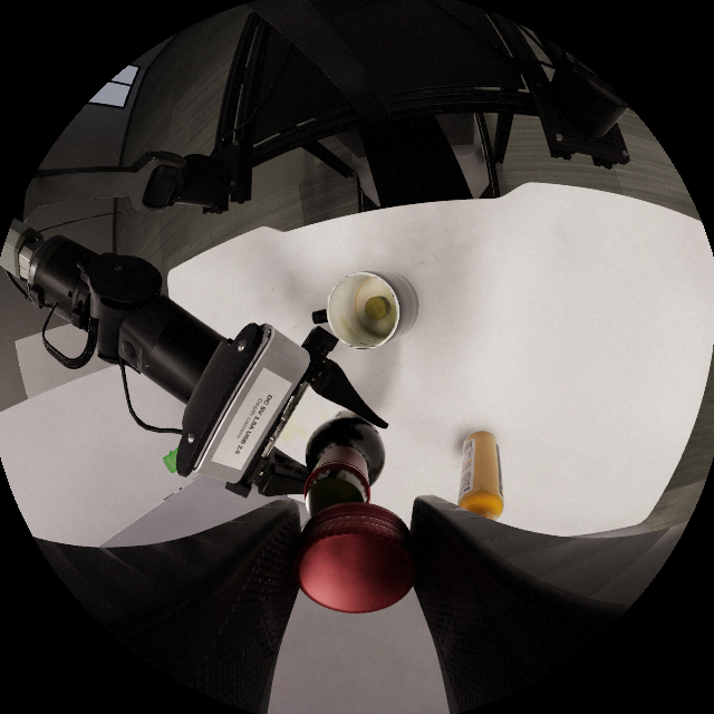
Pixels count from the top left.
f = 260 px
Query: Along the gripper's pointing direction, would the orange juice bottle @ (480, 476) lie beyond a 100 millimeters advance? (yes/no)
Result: Yes
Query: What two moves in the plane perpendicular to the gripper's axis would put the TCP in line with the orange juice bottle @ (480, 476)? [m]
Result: 0.137 meters right and 0.061 meters down
